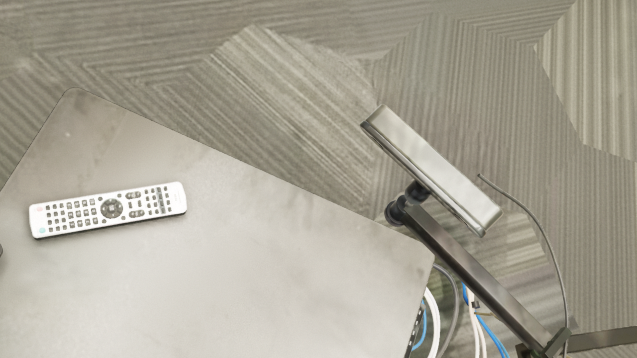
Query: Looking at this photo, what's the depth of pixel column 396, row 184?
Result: 205 cm
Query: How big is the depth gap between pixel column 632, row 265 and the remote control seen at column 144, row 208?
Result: 120 cm
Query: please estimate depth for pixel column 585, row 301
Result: 206 cm
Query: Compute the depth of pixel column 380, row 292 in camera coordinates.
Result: 100 cm
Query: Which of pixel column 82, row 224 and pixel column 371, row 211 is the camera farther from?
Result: Pixel column 371, row 211
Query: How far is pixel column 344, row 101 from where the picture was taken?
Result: 212 cm
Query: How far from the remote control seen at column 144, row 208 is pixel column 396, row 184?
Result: 120 cm
